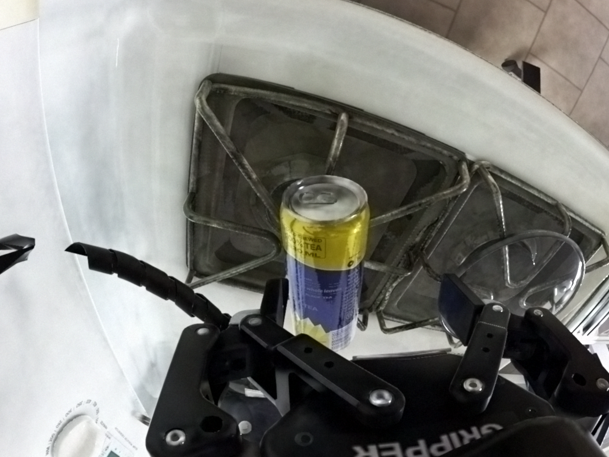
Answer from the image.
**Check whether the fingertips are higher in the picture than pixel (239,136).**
No.

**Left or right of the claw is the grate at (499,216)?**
Hmm, right.

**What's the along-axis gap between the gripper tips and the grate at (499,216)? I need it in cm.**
About 6 cm along the axis.

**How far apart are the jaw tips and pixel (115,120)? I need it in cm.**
22 cm in a straight line.

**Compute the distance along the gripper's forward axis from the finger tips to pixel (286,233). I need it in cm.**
3 cm more.

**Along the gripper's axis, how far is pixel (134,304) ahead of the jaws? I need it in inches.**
Around 7 in forward.

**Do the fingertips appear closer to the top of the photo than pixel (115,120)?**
No.

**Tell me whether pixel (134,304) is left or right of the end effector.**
Left.

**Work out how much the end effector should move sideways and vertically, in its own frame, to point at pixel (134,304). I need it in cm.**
Shift 23 cm left and 10 cm down.

